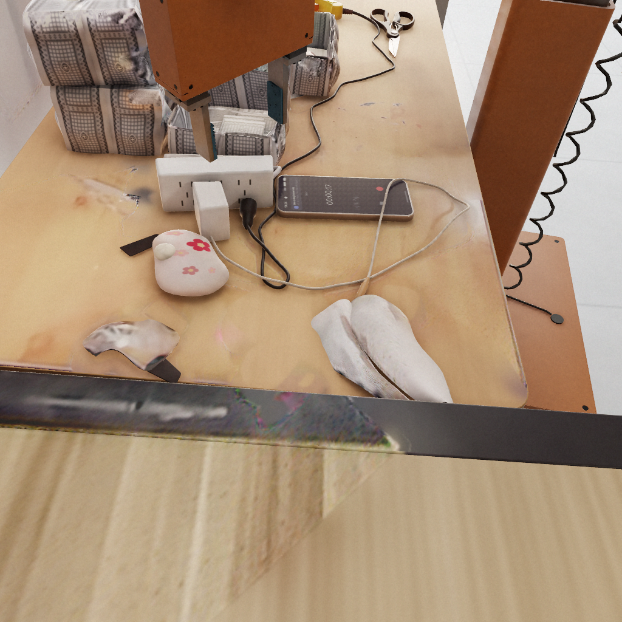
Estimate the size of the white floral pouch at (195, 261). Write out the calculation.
Actual size ≈ 6.5 cm
Opposite edges: (154, 266), (219, 259)
Apparent size = sqrt((219 - 154)^2 + (266 - 259)^2) = 65 px
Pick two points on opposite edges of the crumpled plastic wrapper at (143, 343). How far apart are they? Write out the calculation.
Actual size ≈ 7.4 cm
Opposite edges: (96, 329), (171, 352)
Apparent size = sqrt((171 - 96)^2 + (352 - 329)^2) = 78 px
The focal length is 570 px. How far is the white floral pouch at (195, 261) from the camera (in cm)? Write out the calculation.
Depth = focal length * actual size / apparent size = 570 * 6.5 / 65 = 57.0 cm
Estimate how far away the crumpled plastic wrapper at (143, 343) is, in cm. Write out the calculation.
Depth = focal length * actual size / apparent size = 570 * 7.4 / 78 = 54.1 cm
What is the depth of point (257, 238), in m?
0.638
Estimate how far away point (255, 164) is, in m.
0.661
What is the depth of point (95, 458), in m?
0.430
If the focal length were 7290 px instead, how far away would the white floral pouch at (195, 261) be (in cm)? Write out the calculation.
Depth = focal length * actual size / apparent size = 7290 * 6.5 / 65 = 729.0 cm
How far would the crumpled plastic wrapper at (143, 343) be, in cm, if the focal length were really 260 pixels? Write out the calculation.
Depth = focal length * actual size / apparent size = 260 * 7.4 / 78 = 24.7 cm
